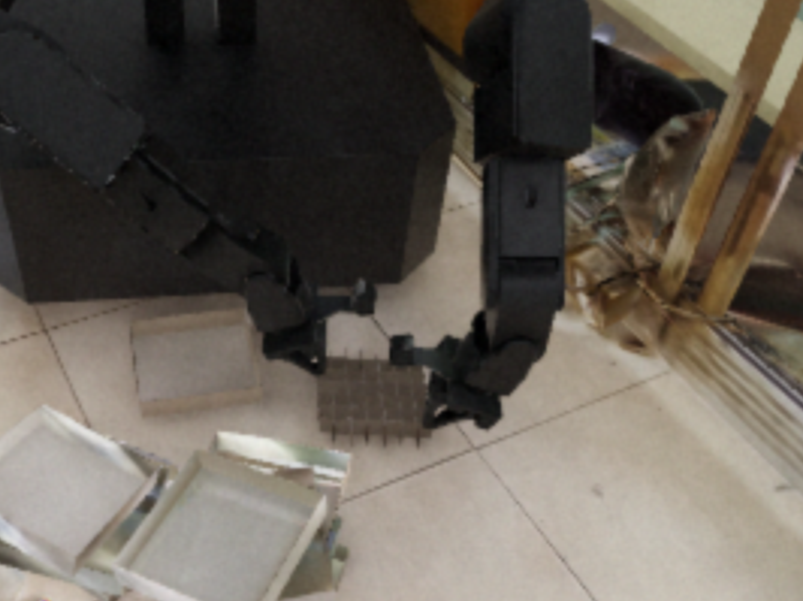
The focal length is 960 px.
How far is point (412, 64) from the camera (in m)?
1.27
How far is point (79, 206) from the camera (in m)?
1.12
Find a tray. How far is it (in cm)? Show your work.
Position in the image: (255, 533)
Opposite edges: (151, 507), (292, 568)
Apparent span = √((292 − 151)² + (568 − 507)²) = 154 px
Real span ≈ 14.8 cm
Depth = focal length × real span / apparent span = 960 × 14.8 / 154 = 92.3 cm
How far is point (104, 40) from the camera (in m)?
1.28
